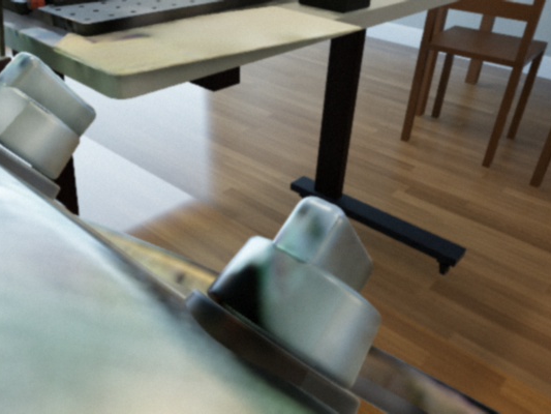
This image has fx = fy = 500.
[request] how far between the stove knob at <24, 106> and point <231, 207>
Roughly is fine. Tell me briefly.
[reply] Just about 165 cm.
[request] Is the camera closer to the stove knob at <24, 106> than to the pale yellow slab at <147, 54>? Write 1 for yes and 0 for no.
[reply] 1
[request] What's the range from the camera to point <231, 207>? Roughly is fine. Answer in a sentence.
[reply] It's about 183 cm away.
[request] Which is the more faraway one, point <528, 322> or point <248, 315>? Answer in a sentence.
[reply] I'd go with point <528, 322>.
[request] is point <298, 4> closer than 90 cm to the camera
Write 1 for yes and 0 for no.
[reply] 1
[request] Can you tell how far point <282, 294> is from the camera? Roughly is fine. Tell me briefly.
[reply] Depth: 11 cm.
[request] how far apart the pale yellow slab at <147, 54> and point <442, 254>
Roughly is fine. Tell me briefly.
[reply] roughly 127 cm
